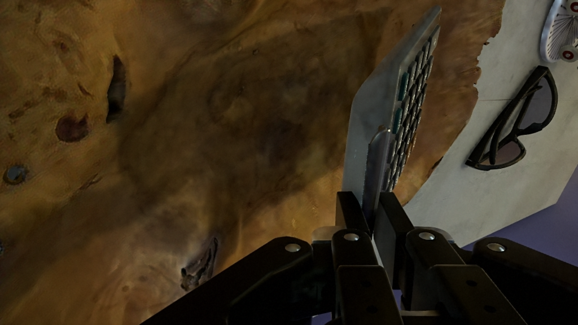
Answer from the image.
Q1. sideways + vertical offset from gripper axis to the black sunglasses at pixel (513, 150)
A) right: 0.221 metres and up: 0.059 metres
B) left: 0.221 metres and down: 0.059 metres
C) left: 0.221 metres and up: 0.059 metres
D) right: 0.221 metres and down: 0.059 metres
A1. D

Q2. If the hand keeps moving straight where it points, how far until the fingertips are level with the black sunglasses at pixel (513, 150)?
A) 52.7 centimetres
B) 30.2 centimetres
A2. B

